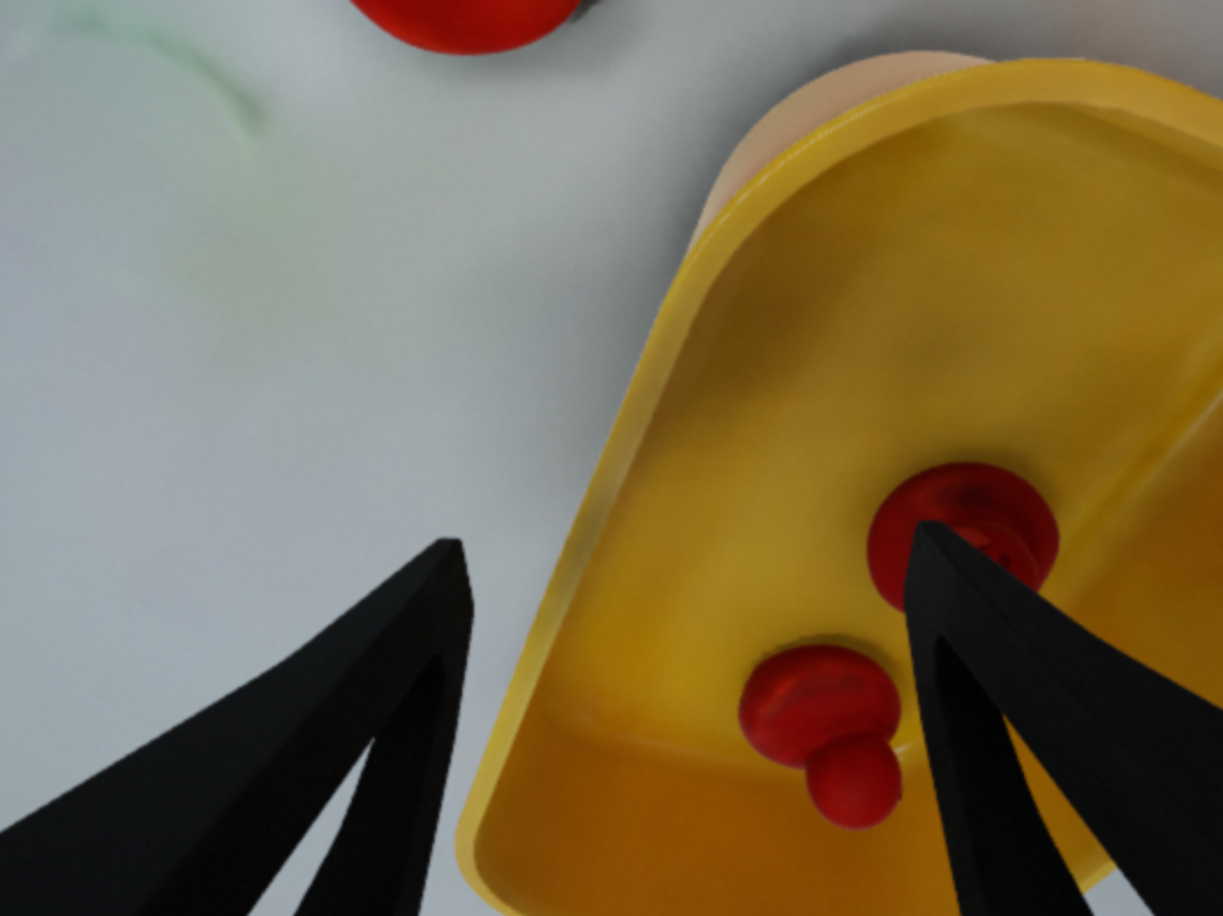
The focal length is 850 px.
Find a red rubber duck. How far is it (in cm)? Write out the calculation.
Pixel: (835, 697)
Edges: (795, 769), (887, 674)
Apparent span = √((887 - 795)² + (769 - 674)²) = 132 px
True span ≈ 4.1 cm
Depth = focal length · true span / apparent span = 850 · 4.1 / 132 = 26.4 cm
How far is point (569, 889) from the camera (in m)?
0.237
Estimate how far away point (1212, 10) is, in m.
0.160
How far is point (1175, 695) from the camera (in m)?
0.068
